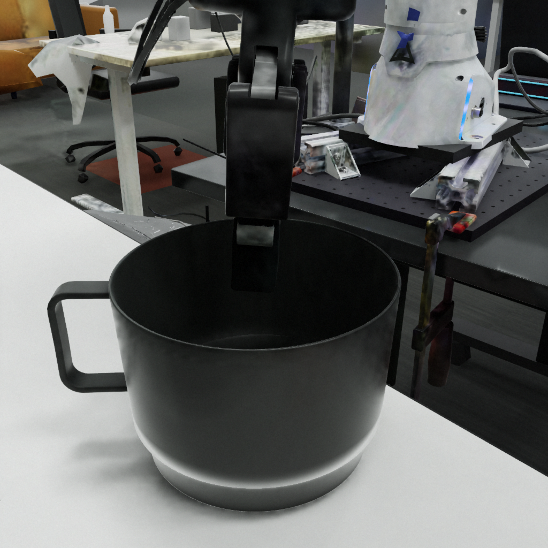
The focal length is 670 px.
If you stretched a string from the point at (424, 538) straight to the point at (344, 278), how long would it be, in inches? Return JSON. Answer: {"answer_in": 5.0}
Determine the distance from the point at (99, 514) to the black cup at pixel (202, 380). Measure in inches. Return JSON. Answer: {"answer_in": 3.5}
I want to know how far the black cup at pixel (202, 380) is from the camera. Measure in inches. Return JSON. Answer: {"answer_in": 9.7}
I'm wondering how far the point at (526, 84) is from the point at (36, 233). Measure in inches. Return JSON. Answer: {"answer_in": 43.4}
